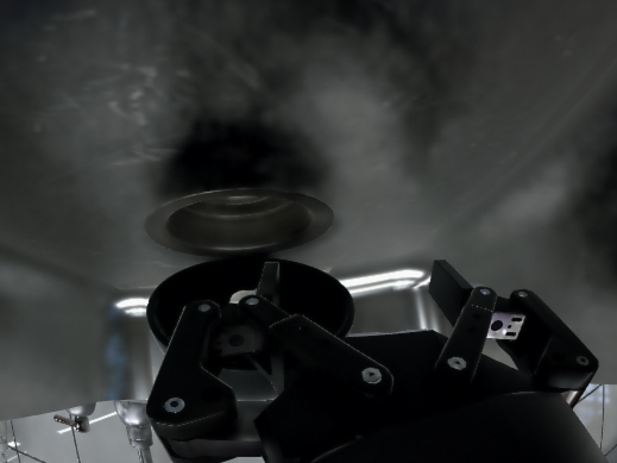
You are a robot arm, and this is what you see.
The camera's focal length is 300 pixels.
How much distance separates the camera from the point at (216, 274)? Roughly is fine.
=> 8 in
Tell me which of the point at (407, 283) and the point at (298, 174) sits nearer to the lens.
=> The point at (298, 174)
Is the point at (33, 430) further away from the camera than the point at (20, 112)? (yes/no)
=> Yes
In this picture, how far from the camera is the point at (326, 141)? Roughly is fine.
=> 4 in
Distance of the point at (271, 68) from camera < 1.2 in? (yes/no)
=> No
